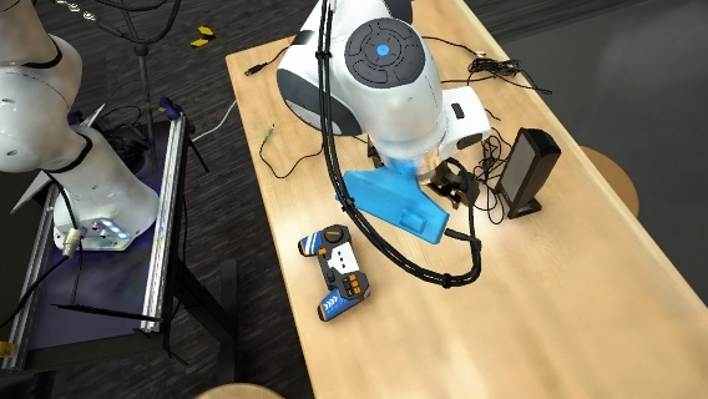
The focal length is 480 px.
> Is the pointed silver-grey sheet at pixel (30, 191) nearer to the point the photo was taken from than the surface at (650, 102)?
yes
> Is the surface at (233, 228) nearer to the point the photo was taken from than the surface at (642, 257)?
no
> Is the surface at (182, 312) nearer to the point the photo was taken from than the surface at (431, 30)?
no
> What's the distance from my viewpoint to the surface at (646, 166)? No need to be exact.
around 202 cm
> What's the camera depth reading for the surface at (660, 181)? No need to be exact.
around 198 cm
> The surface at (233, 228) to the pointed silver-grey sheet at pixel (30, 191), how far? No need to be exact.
around 101 cm
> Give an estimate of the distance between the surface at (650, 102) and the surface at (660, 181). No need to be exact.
around 45 cm
